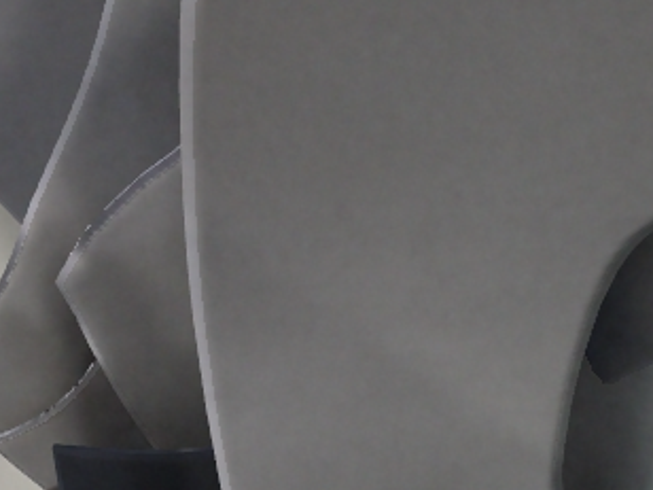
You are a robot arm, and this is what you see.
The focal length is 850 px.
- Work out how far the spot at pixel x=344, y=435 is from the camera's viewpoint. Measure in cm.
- 9.2 cm
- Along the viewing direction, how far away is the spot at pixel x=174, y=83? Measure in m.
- 0.132 m
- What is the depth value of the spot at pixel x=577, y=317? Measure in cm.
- 8.5 cm
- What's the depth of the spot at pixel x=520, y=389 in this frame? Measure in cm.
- 9.1 cm
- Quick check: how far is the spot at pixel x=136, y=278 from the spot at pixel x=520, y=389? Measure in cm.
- 6.2 cm
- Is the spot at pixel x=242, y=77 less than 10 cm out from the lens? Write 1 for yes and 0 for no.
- 1
